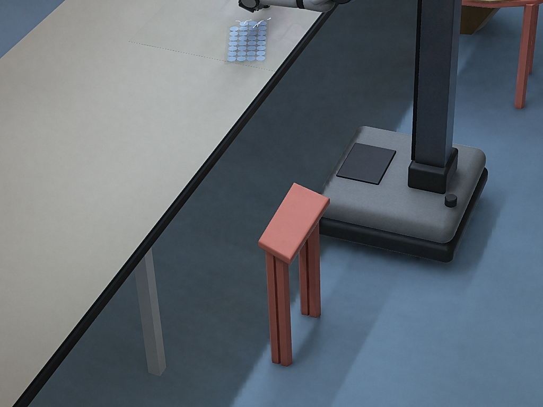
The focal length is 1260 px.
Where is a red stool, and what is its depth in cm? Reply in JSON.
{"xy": [290, 228], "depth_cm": 357.4}
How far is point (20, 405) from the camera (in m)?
2.715
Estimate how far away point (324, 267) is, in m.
4.150
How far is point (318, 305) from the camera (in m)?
3.936
